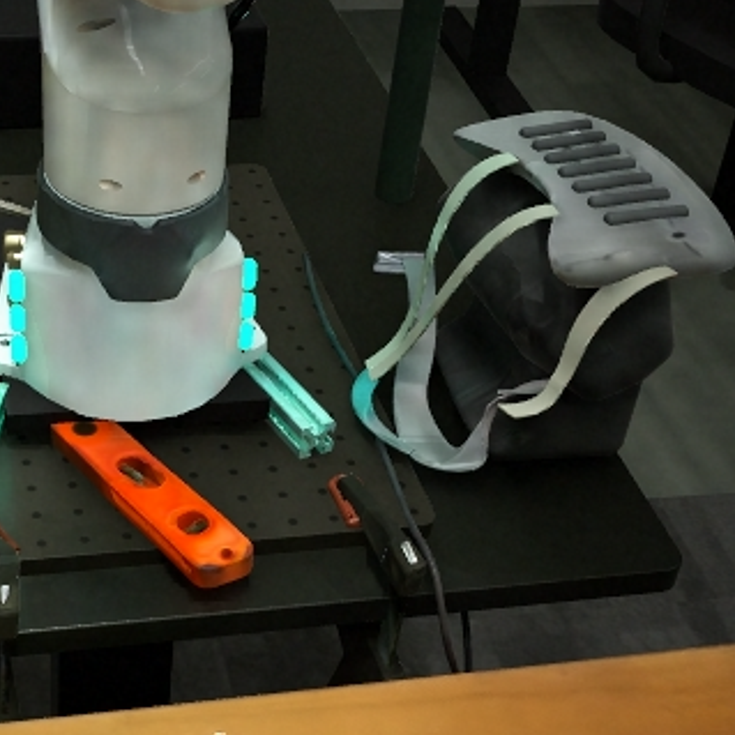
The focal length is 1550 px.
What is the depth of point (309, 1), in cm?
161.3
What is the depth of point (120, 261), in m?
0.917
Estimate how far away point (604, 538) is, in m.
0.967
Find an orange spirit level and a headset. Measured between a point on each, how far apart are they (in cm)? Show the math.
Orange spirit level: pixel (127, 485), depth ≈ 94.2 cm
Headset: pixel (574, 316), depth ≈ 93.1 cm
Difference in the image plane ≈ 28.7 cm
Depth difference = 94.2 - 93.1 = 1.1 cm
Straight-line distance = √(difference in the image plane² + depth difference²) = √(28.7² + 1.1²) = 28.7 cm
